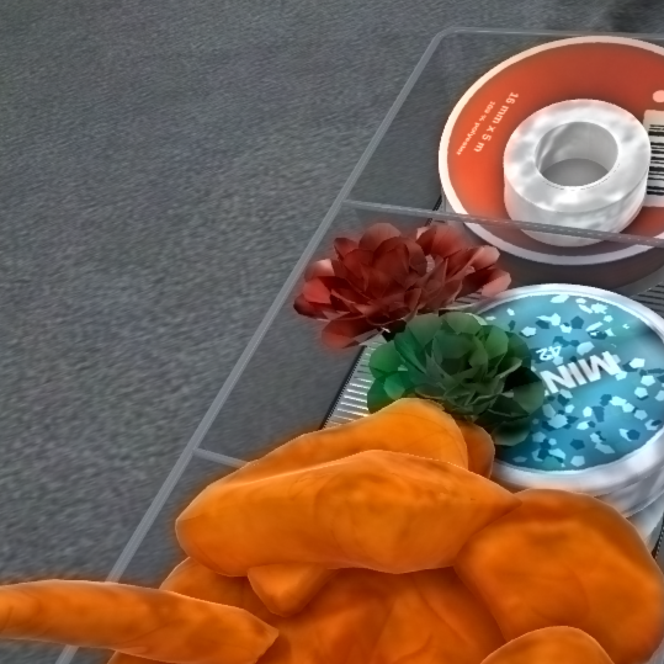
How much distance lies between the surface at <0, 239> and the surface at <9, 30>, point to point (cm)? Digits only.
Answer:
22
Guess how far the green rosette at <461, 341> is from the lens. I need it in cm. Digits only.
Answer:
25
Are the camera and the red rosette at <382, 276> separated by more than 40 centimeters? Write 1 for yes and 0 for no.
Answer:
0
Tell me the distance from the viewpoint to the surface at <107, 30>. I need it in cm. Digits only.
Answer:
56
